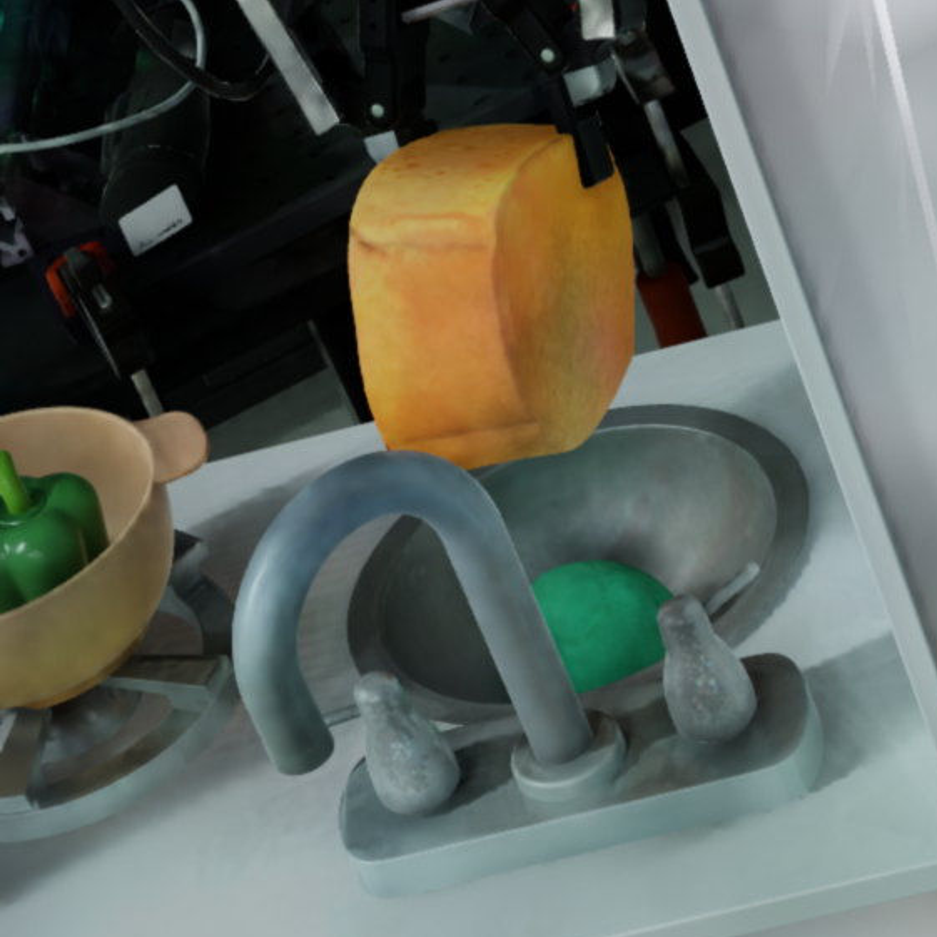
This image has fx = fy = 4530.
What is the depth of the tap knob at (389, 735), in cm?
151.0
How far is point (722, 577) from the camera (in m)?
1.600
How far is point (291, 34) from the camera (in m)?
1.510
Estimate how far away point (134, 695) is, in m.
1.563
